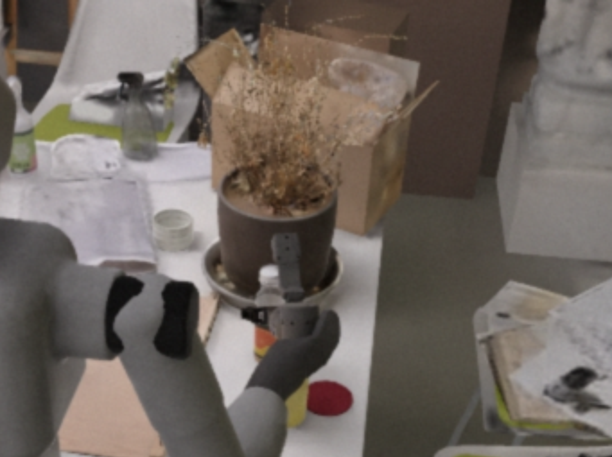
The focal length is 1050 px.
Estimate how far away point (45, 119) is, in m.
3.151
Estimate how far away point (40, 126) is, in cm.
311.3
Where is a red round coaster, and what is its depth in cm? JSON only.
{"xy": [341, 400], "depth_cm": 180.0}
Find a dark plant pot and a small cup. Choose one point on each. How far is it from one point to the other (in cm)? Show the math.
Dark plant pot: at (275, 189), depth ≈ 192.3 cm
Small cup: at (171, 228), depth ≈ 211.3 cm
Gap across the image ≈ 21.7 cm
Depth gap = 211.3 - 192.3 = 19.0 cm
Total distance = √(gap across the image² + depth gap²) = √(21.7² + 19.0²) = 28.8 cm
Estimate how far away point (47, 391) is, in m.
1.096
